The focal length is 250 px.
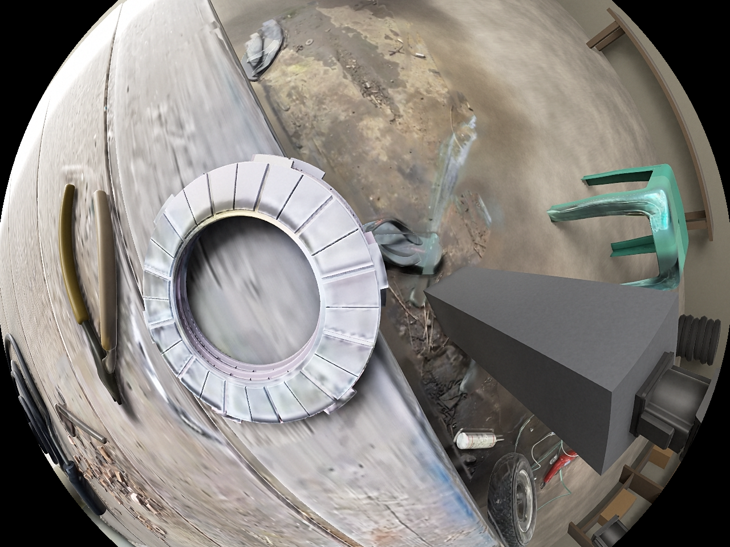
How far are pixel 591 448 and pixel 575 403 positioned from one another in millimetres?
61

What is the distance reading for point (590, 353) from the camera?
0.495 ft

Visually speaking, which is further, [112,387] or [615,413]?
[615,413]

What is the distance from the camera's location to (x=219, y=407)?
0.259 ft

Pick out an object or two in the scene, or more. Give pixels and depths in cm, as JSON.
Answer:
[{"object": "white cylindrical container", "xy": [479, 441], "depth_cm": 65.2}, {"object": "green plastic seat", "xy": [642, 202], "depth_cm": 36.7}, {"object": "pliers", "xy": [105, 284], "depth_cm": 7.7}]

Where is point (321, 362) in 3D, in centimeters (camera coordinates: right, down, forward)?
(-1.4, 2.9, 7.8)

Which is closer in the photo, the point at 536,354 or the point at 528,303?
the point at 536,354

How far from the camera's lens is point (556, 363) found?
0.573 feet

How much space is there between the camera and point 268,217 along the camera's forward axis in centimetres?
7.5

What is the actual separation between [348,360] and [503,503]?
898mm

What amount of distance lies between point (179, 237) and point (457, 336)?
0.559 metres

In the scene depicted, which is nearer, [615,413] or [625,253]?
[615,413]

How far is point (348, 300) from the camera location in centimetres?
7.6

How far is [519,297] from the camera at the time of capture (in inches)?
13.04

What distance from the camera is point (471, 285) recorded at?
0.500m

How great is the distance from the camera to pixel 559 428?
195mm

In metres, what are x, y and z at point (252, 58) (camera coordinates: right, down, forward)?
(-0.371, -0.710, 0.568)
